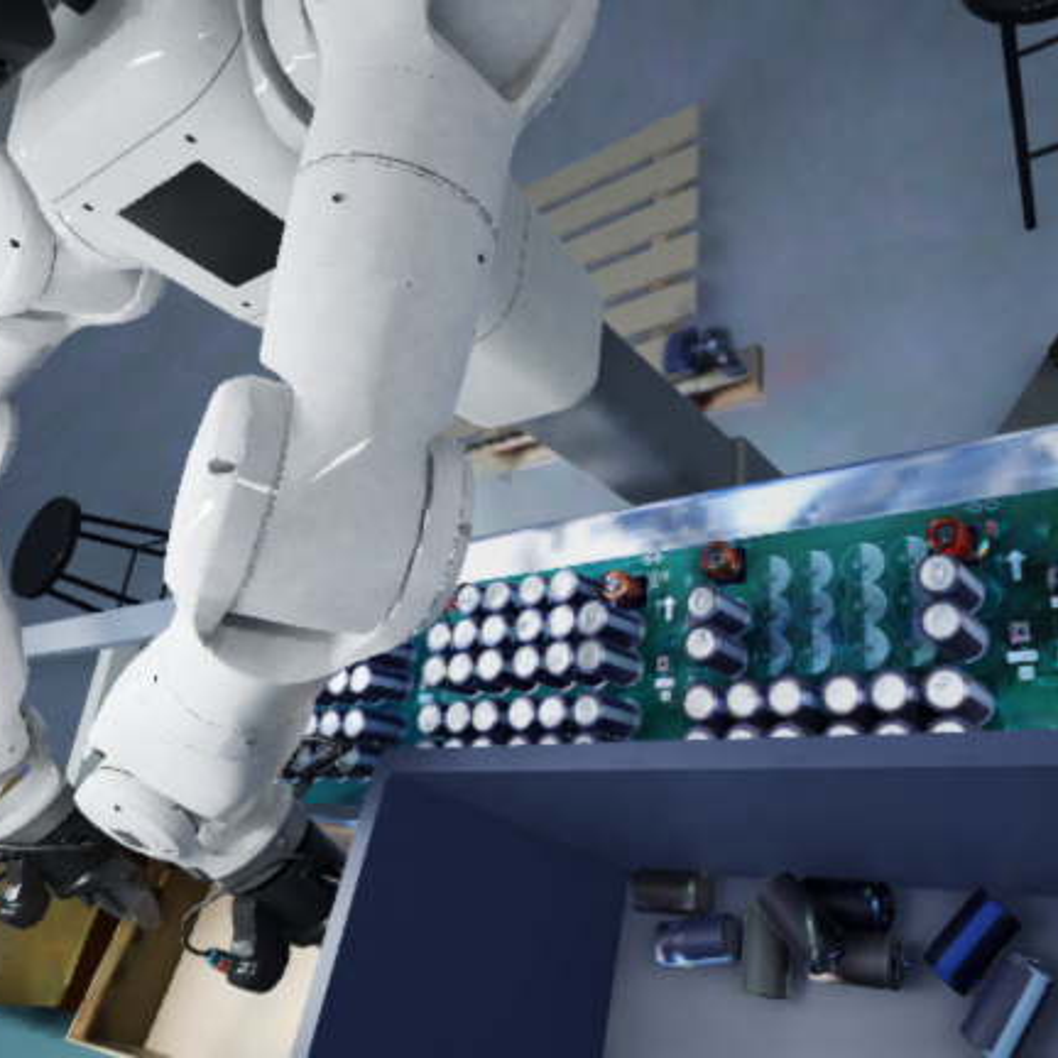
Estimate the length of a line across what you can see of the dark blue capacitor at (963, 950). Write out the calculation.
True size ≈ 6.9 cm
Edges: (936, 984), (1001, 904)
Size in pixels = √((1001 − 936)² + (984 − 904)²) = 103 px
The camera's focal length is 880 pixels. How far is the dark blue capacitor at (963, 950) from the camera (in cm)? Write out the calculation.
Depth = focal length × true size ÷ size in pixels = 880 × 6.9 ÷ 103 = 59.0 cm
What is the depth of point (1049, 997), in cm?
55.6
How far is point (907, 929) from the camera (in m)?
0.632
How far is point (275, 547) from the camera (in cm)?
34.0
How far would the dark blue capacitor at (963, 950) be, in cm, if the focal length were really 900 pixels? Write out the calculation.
Depth = focal length × true size ÷ size in pixels = 900 × 6.9 ÷ 103 = 60.3 cm
